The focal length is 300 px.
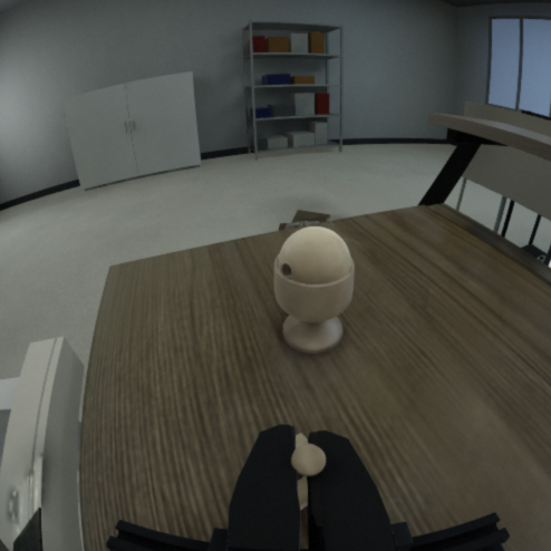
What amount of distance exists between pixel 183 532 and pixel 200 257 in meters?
0.24

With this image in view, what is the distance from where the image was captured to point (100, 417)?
0.485ft

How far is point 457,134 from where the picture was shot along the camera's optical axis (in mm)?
306

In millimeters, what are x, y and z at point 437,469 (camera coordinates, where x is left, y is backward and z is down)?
(-79, -113, 100)

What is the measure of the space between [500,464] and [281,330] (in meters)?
0.17

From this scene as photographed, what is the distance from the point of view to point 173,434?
143mm

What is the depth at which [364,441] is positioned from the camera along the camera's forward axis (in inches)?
5.29

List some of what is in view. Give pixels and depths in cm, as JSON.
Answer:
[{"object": "wooden ball", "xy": [298, 258], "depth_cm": 15.3}, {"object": "wooden egg cup", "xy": [310, 330], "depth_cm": 18.9}]

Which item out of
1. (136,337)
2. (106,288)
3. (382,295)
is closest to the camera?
(136,337)

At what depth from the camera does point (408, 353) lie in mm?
179

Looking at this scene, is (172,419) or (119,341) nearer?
(172,419)

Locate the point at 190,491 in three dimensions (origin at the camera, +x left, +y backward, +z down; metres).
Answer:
(0.043, -0.116, 0.106)

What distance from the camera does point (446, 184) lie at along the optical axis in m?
0.37

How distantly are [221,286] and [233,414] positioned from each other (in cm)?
12.2

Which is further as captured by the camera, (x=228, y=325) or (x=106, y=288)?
(x=106, y=288)

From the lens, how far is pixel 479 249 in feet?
0.90

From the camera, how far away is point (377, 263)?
10.48 inches

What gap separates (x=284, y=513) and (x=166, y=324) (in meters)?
0.19
